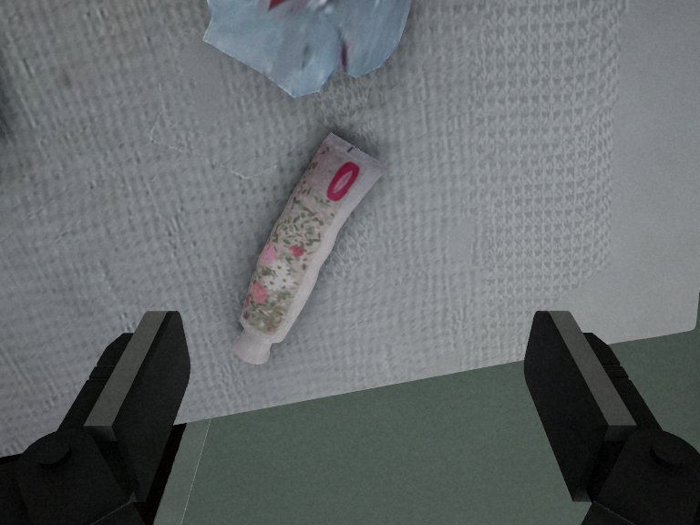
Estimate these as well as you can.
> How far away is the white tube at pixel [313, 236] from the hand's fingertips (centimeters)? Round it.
About 24 centimeters.
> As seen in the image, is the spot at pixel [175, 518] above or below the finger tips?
Below.
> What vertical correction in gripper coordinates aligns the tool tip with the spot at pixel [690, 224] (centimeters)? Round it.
Down: 10 centimeters.
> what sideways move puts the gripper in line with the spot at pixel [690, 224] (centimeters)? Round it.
Right: 25 centimeters.
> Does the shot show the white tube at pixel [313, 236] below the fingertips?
No.
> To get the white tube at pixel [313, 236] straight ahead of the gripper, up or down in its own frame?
Down.
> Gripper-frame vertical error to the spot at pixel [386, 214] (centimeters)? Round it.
Down: 9 centimeters.
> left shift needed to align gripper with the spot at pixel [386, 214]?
No.
